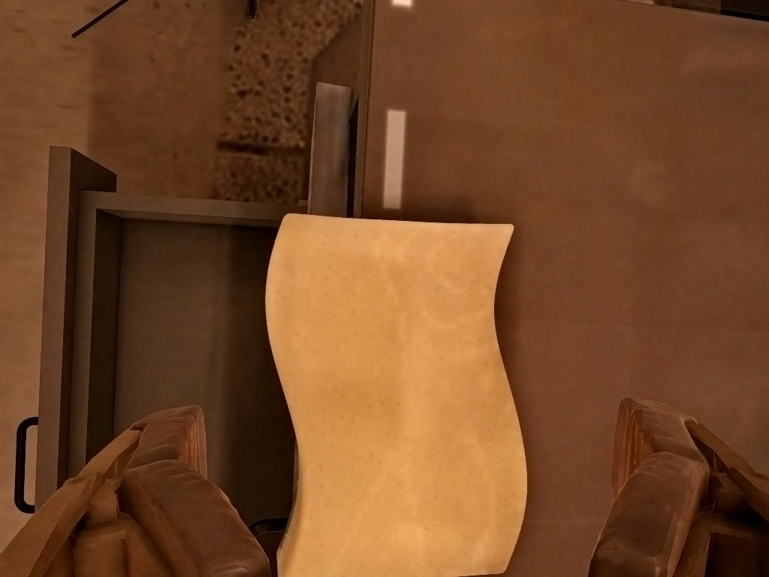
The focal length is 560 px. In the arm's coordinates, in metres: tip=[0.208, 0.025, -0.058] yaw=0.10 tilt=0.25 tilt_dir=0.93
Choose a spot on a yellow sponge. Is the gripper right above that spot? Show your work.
Yellow sponge: pixel (393, 481)
Spot straight below the gripper: (395, 411)
Gap right in the picture ≈ -0.001 m
Gap up in the picture ≈ -0.021 m
Picture right, in the arm's axes = (cos(yaw), sin(yaw)) = (cos(0.10), sin(0.10)) = (0.995, 0.100)
Picture up, in the arm's axes = (-sin(yaw), cos(yaw)) = (-0.100, 0.995)
Move = gap right * picture right + gap up * picture up = -0.001 * (0.995, 0.100) + (-0.021) * (-0.100, 0.995) = (0.001, -0.021) m
Target = tip + move = (0.208, 0.025) + (0.001, -0.021) = (0.209, 0.004) m
Distance to move = sqrt(0.001^2 + (-0.021)^2) = 0.021 m
Lined up (within 0.02 m)? 0.021 >= 0.02, so no
